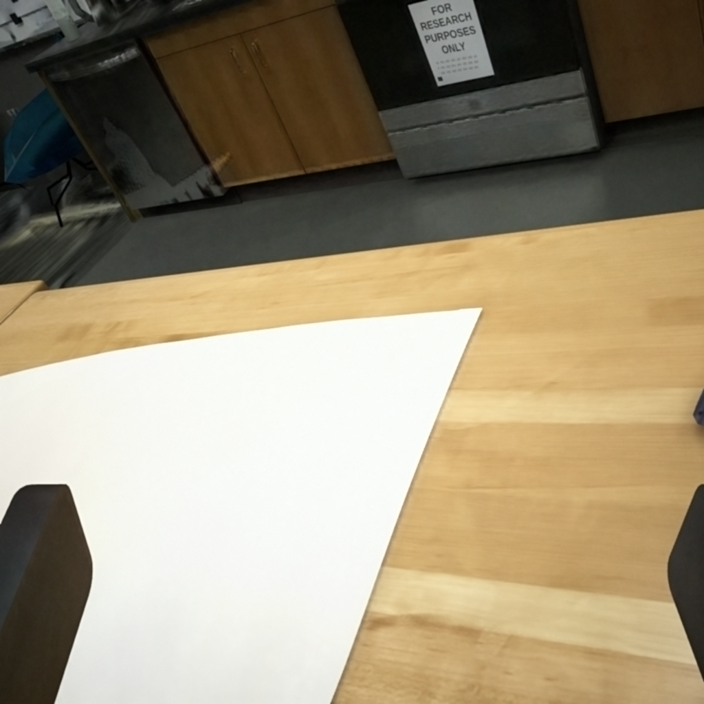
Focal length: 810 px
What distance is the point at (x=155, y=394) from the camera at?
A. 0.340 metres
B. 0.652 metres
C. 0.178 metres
B
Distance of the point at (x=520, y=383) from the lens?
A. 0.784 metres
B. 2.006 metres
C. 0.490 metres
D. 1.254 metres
C
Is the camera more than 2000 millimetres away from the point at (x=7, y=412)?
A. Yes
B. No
B
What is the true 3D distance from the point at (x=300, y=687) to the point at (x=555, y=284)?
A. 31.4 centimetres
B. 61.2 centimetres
A
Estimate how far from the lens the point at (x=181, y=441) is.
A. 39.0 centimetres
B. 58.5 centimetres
B
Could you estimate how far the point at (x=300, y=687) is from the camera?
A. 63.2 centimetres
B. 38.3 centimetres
B
